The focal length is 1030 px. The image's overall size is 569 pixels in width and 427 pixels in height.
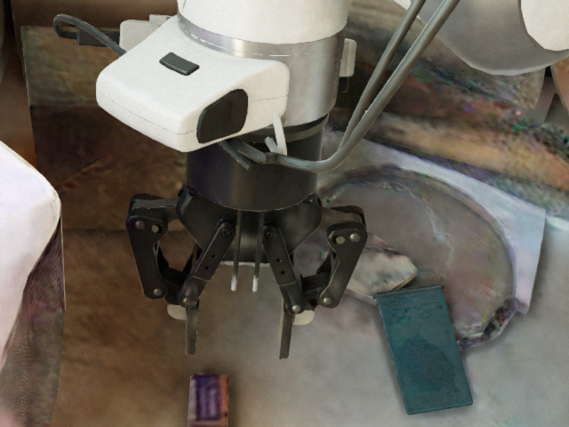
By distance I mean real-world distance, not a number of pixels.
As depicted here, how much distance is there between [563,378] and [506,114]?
23.9 cm

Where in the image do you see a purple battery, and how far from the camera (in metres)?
(210, 402), 0.684 metres

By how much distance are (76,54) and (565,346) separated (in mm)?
416

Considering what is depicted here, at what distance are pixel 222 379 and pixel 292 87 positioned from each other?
25.9cm

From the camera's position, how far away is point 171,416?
69.4 centimetres

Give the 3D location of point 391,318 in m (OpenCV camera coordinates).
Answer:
(0.078, 0.077, 0.753)

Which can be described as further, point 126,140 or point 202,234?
point 126,140

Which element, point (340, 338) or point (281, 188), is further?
point (340, 338)

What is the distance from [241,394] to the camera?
0.711 m

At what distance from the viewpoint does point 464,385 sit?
2.362 ft

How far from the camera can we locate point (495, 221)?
2.722ft

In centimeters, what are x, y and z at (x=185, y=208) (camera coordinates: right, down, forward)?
(-5.6, -0.3, 58.3)

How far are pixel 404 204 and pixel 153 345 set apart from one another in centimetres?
24.6

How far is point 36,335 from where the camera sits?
47.7cm

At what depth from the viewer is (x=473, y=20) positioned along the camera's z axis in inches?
17.68

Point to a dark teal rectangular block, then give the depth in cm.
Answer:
[405,320], 75.2 cm

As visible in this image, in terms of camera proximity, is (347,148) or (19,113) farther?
(19,113)

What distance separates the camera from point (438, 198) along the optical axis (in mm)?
854

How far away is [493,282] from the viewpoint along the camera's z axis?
0.798 m
